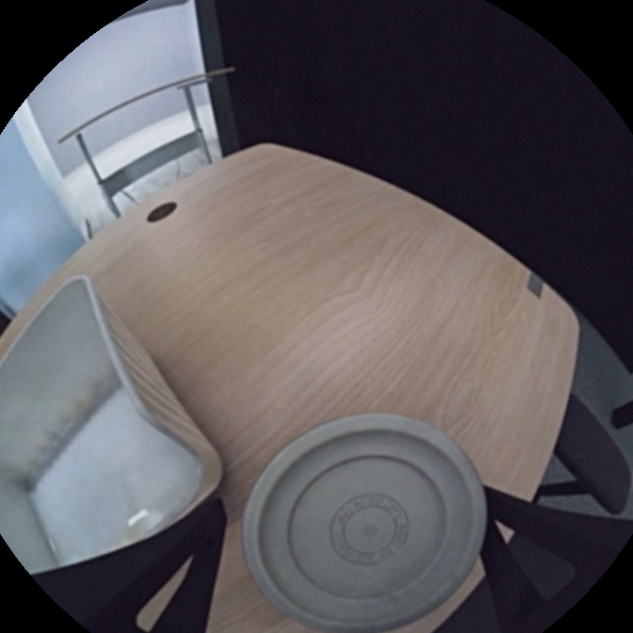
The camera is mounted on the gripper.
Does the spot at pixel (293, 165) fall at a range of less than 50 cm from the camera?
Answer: Yes
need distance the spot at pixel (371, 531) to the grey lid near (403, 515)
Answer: About 1.2 cm
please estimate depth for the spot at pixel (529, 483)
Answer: About 11.6 cm
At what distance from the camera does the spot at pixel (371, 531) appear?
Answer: About 5.9 cm
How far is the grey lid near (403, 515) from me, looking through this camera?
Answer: About 6.2 cm
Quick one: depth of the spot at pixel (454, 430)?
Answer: About 14.7 cm
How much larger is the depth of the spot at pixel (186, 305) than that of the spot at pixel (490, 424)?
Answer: About 6.0 cm
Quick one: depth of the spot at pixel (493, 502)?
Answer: About 5.9 cm
